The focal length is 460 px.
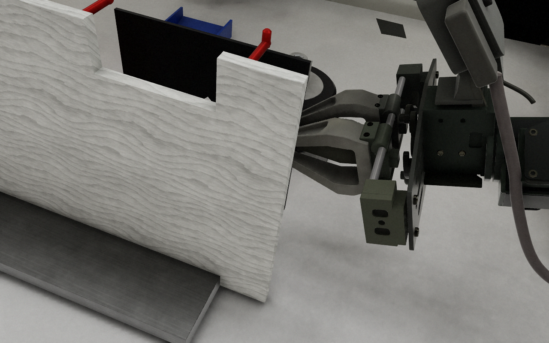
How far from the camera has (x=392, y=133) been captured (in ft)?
1.034

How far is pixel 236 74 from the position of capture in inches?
8.94

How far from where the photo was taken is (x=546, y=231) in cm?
44.7

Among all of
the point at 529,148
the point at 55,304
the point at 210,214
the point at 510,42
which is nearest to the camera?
the point at 529,148

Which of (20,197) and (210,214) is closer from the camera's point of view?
(210,214)

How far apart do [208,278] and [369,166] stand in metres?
0.153

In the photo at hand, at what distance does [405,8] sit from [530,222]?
635 mm

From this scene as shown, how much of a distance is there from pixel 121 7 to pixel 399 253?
53.6 cm

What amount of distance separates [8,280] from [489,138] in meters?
0.353

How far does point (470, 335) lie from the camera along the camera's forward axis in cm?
35.9

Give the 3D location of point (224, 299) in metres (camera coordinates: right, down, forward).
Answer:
(-0.039, 0.100, 0.358)

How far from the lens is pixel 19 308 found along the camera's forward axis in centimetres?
33.6

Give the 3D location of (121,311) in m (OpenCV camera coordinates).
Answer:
(-0.108, 0.099, 0.325)

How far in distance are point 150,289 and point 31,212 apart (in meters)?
0.127

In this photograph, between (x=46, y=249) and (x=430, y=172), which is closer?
(x=430, y=172)

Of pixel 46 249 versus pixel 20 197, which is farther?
pixel 20 197

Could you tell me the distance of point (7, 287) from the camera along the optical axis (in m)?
0.346

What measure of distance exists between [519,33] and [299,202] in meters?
0.651

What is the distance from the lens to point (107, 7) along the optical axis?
2.221 feet

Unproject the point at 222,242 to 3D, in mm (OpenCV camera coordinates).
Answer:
(-36, 50, 324)

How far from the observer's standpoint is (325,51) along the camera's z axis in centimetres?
65.3

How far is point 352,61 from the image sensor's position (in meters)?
0.640

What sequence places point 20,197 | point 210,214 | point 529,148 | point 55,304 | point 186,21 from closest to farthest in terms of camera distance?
point 529,148 < point 210,214 < point 55,304 < point 20,197 < point 186,21
